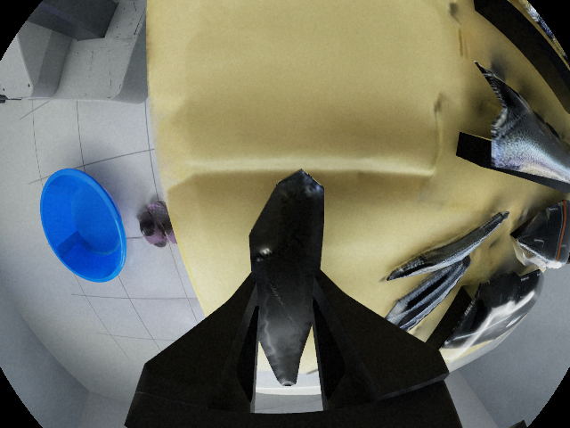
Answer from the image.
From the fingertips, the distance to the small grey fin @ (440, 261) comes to 102 millimetres.
